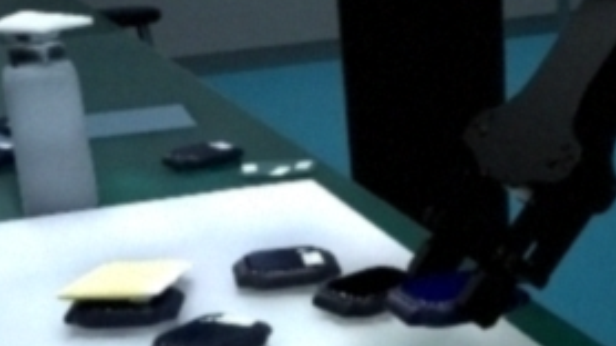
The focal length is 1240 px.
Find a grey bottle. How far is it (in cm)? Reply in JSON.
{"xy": [65, 187], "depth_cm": 82.8}
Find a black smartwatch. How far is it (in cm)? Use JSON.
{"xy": [426, 307], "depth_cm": 49.8}
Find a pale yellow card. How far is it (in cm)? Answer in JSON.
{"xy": [127, 273], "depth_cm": 64.7}
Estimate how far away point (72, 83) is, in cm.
80.6
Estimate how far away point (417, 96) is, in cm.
93.2
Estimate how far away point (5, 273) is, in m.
0.715
